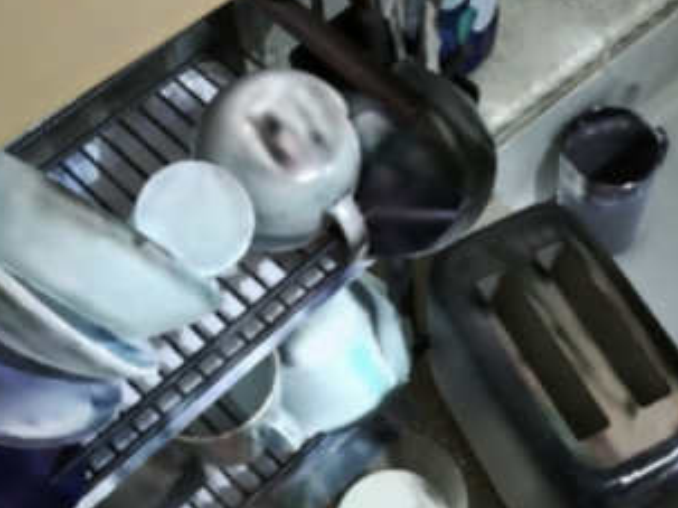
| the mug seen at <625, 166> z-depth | 55.3 inches |
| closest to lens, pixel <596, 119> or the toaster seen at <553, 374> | the toaster seen at <553, 374> |
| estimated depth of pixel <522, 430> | 35.0 inches |
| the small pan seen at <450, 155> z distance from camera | 30.7 inches |
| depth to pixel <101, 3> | 20.7 inches |
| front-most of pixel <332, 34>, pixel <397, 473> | pixel <332, 34> |
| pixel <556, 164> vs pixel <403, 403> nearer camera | pixel <403, 403> |
